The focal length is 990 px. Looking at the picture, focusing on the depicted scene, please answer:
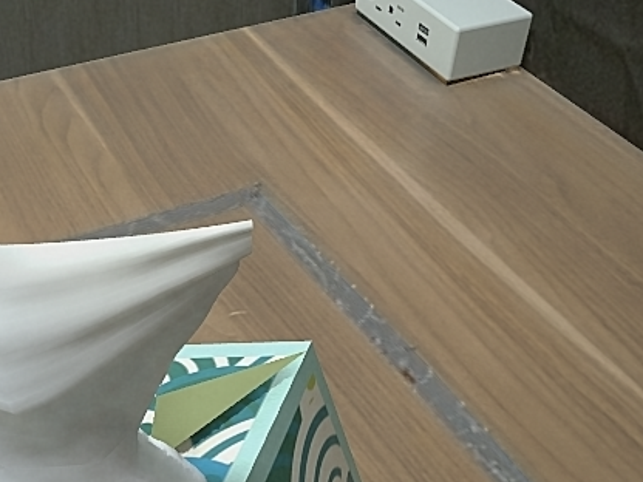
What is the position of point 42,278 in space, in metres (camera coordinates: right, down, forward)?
(-0.034, 0.005, 0.117)

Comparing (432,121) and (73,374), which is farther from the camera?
(432,121)

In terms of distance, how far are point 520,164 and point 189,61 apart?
275 millimetres

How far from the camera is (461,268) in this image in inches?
24.11

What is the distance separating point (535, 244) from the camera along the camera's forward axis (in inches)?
25.01

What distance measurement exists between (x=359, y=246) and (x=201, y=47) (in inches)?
10.98

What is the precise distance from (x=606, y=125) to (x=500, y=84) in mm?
88

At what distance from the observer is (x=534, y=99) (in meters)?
0.776

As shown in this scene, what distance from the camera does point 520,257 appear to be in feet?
2.049

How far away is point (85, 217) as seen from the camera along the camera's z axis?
2.059 ft

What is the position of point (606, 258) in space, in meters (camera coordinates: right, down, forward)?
(0.175, 0.012, 0.629)

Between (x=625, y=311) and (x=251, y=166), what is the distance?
26.0cm

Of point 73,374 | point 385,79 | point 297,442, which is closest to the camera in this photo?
point 73,374

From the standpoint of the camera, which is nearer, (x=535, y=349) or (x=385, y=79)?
(x=535, y=349)

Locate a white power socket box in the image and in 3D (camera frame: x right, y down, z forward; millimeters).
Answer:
[449,44], at (95, -148, 766)

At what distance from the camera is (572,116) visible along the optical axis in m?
0.760

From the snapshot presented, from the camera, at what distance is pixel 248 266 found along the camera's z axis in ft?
1.968

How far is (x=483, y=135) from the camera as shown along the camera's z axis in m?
0.732
